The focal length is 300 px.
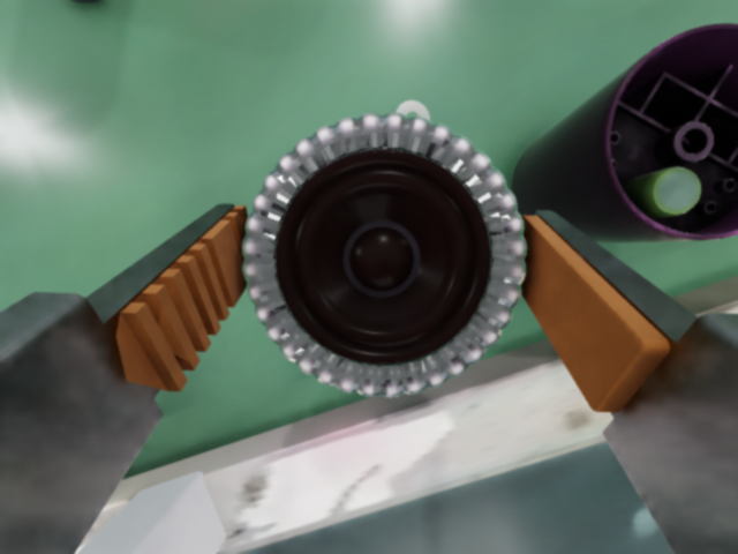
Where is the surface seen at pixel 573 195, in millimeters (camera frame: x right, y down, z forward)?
(75, -30, 110)

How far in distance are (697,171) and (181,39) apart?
0.242m

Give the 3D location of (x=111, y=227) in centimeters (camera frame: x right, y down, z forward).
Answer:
(-15.0, -2.9, 17.6)

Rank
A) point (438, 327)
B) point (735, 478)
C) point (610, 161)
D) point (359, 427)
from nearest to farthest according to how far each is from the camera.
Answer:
1. point (735, 478)
2. point (438, 327)
3. point (610, 161)
4. point (359, 427)

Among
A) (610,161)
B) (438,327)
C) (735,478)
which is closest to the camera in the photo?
(735,478)

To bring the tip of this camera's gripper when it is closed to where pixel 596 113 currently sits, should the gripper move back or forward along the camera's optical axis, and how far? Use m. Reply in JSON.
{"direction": "forward", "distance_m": 0.024}

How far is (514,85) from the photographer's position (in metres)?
0.160

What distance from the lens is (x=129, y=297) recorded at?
41mm

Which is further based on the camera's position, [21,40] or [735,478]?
[21,40]

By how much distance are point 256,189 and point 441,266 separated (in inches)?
5.50

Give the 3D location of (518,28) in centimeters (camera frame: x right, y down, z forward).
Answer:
(7.8, -13.0, 15.8)

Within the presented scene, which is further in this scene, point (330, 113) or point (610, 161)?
point (330, 113)

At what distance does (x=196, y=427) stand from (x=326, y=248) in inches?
7.06

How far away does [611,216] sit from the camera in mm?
100

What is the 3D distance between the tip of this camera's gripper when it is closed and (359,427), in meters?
0.117

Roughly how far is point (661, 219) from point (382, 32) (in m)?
0.155

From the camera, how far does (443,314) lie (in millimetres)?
62

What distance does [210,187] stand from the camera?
171 millimetres

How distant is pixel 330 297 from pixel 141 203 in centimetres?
17.0

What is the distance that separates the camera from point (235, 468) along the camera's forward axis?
15.7 centimetres

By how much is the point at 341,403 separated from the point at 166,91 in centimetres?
20.3

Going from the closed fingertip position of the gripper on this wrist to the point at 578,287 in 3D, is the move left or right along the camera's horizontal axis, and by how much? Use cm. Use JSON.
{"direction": "right", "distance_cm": 3.0}

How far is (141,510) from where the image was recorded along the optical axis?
14.2 cm

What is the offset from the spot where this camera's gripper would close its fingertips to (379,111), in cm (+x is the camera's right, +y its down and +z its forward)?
(0.3, -8.1, 9.2)

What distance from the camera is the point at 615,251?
0.164 metres

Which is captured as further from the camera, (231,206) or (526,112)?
(526,112)

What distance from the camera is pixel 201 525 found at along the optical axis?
14.7 centimetres
